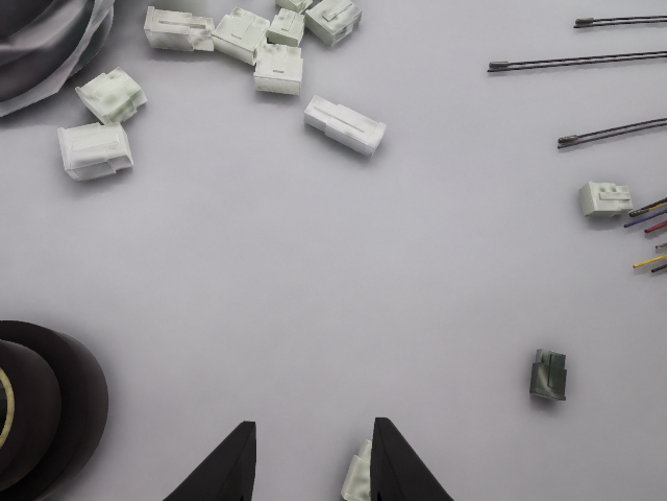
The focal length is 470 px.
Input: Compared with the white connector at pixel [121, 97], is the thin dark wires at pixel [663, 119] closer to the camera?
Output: Nope.
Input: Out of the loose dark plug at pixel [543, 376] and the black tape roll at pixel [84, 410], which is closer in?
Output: The black tape roll.
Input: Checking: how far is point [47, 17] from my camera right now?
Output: 19.4 centimeters.
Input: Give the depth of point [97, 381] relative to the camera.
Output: 16.7 centimeters.
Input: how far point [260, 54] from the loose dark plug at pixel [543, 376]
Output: 18.2 centimeters.
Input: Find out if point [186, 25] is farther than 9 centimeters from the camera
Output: Yep.
